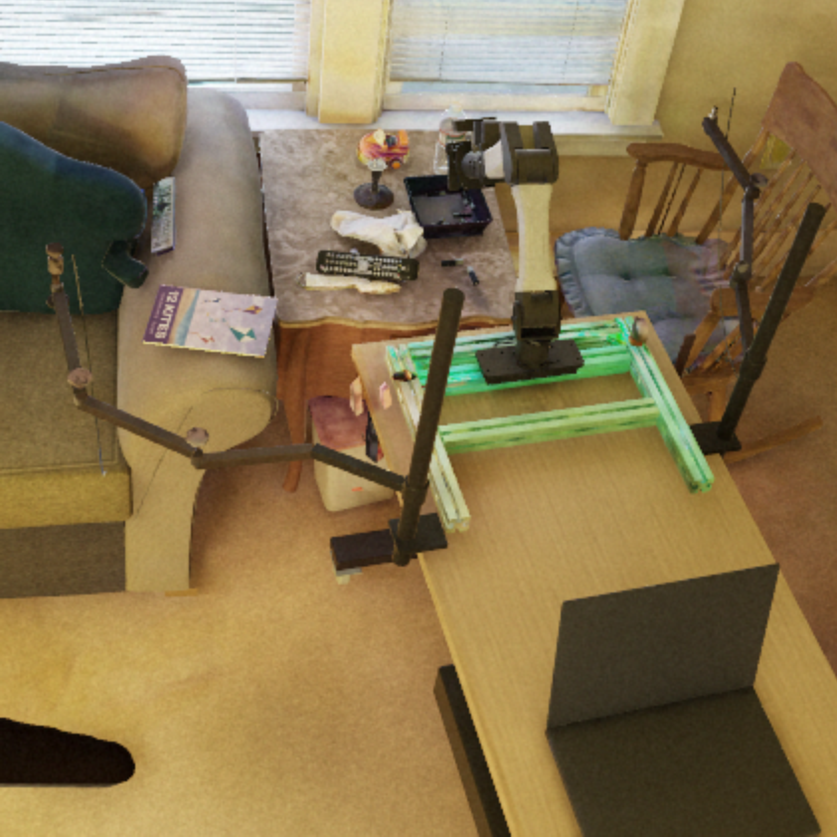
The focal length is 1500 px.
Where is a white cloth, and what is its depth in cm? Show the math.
Location: (356, 225)
Endpoints: (340, 233), (420, 233)
Size in the image = 420 - 340 = 80 px
Physical size ≈ 18.3 cm
Depth = focal length · physical size / size in the image = 1500 · 18.3 / 80 = 343.1 cm
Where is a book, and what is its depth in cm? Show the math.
Location: (171, 327)
Endpoints: (151, 313), (271, 327)
Size in the image = √((271 - 151)² + (327 - 313)²) = 121 px
Physical size ≈ 23.0 cm
Depth = focal length · physical size / size in the image = 1500 · 23.0 / 121 = 285.1 cm
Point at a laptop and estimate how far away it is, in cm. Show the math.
Location: (625, 764)
Endpoints: (546, 739), (761, 705)
Size in the image = √((761 - 546)² + (739 - 705)²) = 218 px
Physical size ≈ 36.0 cm
Depth = focal length · physical size / size in the image = 1500 · 36.0 / 218 = 247.7 cm
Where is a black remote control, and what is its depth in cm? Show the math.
Location: (392, 271)
Endpoints: (316, 260), (419, 270)
Size in the image = √((419 - 316)² + (270 - 260)²) = 103 px
Physical size ≈ 22.2 cm
Depth = focal length · physical size / size in the image = 1500 · 22.2 / 103 = 323.3 cm
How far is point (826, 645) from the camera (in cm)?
342.0
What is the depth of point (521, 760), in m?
2.283
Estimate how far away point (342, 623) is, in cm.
326.6
